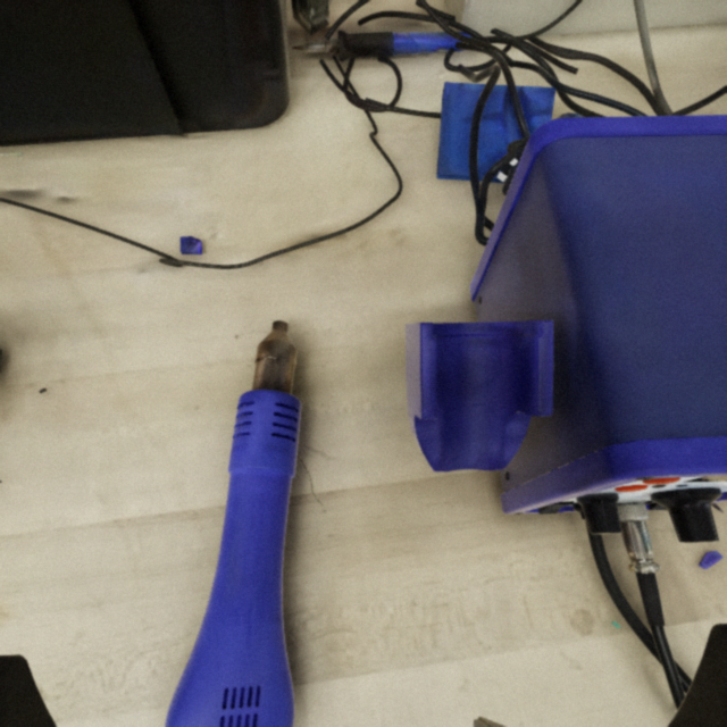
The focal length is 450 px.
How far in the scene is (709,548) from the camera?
0.256 metres

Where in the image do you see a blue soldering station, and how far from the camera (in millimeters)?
[637,206], 177 millimeters

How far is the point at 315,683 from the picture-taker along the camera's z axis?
229 mm

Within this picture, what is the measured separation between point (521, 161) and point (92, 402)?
0.282 meters

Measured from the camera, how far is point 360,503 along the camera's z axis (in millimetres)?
264

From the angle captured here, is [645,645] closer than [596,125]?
No

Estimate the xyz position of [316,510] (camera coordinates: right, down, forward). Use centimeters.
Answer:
(-2.7, 8.5, 26.2)

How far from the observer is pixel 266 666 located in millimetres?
204

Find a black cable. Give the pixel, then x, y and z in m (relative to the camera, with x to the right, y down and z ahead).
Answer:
(660, 642), at (0.140, 0.131, 0.213)

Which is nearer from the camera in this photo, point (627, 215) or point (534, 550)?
point (627, 215)

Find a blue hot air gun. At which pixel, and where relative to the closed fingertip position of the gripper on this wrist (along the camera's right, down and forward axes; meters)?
(234, 685), offset (-0.057, 0.033, 0.068)

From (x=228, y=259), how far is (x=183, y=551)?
0.196 meters

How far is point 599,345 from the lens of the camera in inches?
6.19

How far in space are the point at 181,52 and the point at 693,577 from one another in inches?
18.09

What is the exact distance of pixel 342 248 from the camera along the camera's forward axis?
0.335 m

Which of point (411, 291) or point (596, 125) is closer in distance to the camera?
point (596, 125)

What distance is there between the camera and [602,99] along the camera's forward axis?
30.3 centimetres

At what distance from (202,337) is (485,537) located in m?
0.217

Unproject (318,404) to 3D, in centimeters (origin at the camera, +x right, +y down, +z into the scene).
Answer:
(-2.8, 2.6, 28.7)

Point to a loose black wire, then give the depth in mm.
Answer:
(165, 260), 317 mm

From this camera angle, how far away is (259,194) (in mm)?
354

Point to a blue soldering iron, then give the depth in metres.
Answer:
(353, 50), 0.403 metres
